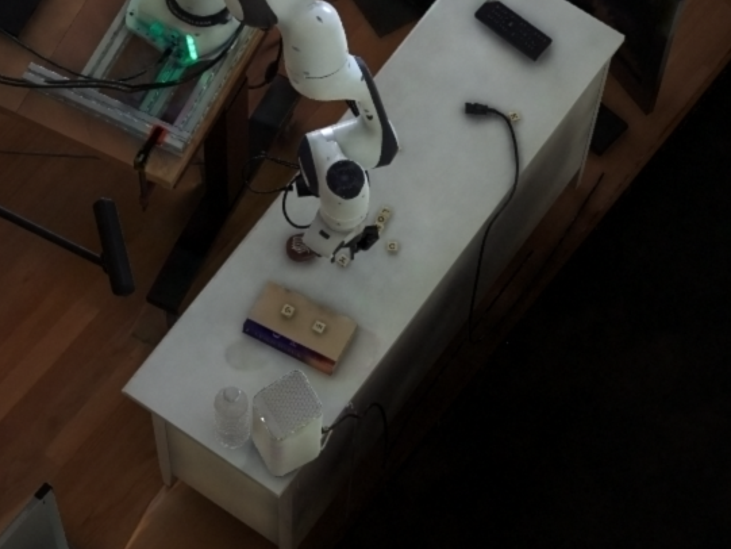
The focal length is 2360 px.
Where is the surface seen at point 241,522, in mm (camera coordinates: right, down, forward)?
(-262, 522, 4977)

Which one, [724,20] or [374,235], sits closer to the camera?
[374,235]

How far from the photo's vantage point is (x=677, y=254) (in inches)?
207.48

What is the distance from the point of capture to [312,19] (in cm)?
397.0

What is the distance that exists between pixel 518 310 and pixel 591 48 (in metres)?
0.688

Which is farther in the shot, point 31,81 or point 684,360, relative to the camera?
point 684,360

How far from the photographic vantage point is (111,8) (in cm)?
465.0

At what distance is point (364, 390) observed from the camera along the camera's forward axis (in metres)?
4.535

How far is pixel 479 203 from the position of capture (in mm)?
4615

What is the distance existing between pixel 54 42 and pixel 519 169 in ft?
3.104

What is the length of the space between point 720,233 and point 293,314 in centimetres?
125.9

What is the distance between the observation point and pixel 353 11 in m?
5.510

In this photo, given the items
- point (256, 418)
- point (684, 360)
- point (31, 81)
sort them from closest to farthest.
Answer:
point (256, 418), point (31, 81), point (684, 360)

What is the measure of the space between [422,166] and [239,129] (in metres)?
0.462

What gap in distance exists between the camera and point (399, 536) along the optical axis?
4.974 m

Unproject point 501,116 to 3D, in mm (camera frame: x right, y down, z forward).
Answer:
(273, -314, 4698)

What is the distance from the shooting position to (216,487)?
4774mm
